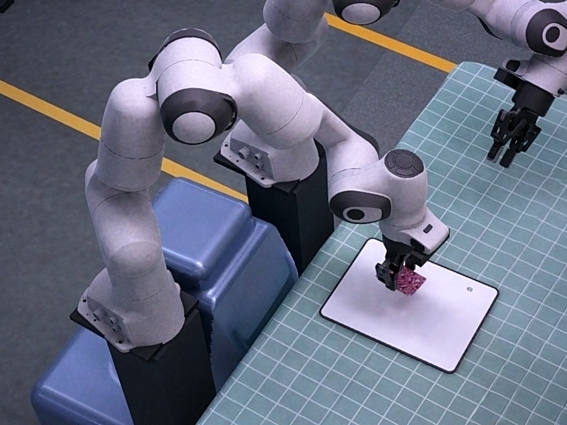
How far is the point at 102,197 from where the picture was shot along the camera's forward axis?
210.8 centimetres

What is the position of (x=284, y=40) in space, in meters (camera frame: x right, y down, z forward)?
(0.003, -0.329, 2.264)

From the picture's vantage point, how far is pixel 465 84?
2.768 meters

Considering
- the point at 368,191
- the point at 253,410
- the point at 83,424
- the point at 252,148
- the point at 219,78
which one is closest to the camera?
the point at 219,78

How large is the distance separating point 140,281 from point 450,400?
0.626 meters

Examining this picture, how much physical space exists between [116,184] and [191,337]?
52.8 cm

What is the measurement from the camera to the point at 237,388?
2.291m

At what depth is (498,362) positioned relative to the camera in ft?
7.514

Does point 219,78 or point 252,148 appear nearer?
point 219,78

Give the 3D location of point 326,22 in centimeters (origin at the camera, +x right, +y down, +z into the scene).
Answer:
(8.8, -38.5, 240.6)

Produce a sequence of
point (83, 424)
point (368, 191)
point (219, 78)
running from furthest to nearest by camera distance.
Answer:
point (83, 424), point (368, 191), point (219, 78)

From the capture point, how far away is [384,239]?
2236 millimetres

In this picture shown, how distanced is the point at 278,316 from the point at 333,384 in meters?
0.193

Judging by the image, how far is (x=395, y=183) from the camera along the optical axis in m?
2.082

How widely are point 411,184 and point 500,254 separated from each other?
1.490ft

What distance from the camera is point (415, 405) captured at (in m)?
2.242

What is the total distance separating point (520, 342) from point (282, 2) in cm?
80.0

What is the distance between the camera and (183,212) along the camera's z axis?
2.540 m

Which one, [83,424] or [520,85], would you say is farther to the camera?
[83,424]

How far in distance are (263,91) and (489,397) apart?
2.511ft

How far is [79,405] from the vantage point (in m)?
2.800

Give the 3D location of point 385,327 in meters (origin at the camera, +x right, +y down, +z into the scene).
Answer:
(0.203, 0.228, 2.354)

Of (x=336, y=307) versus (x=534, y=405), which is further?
(x=336, y=307)
